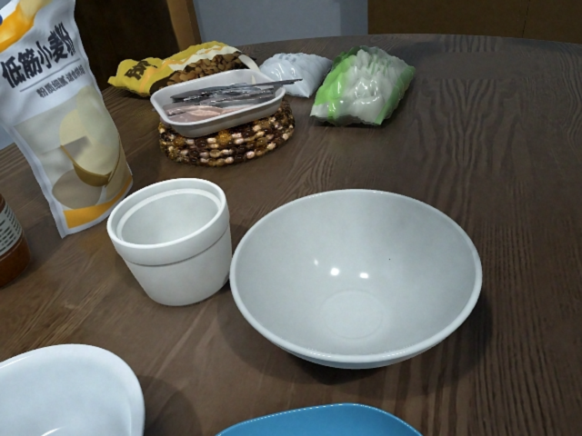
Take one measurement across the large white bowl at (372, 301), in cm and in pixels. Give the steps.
True size ≈ 14.0 cm
Opposite edges: (229, 278), (481, 278)
Apparent size = 481 − 229 = 252 px
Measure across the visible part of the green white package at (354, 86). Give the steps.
True size ≈ 9.7 cm
Opposite edges: (329, 73), (394, 108)
Apparent size = √((394 − 329)² + (108 − 73)²) = 74 px
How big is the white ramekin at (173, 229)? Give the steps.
True size ≈ 10.0 cm
Opposite edges: (151, 184), (208, 297)
Apparent size = √((208 − 151)² + (297 − 184)²) = 127 px
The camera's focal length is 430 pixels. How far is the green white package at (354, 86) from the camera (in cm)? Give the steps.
Distance = focal length × true size / apparent size = 430 × 9.7 / 74 = 56.4 cm
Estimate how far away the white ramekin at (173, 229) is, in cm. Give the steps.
Distance = focal length × true size / apparent size = 430 × 10.0 / 127 = 33.9 cm
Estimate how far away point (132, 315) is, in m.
0.320
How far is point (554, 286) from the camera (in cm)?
29.9
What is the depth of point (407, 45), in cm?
77.6
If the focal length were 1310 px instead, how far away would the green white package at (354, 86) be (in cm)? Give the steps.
Distance = focal length × true size / apparent size = 1310 × 9.7 / 74 = 171.7 cm
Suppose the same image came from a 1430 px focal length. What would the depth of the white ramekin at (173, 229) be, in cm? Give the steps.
Distance = focal length × true size / apparent size = 1430 × 10.0 / 127 = 112.6 cm
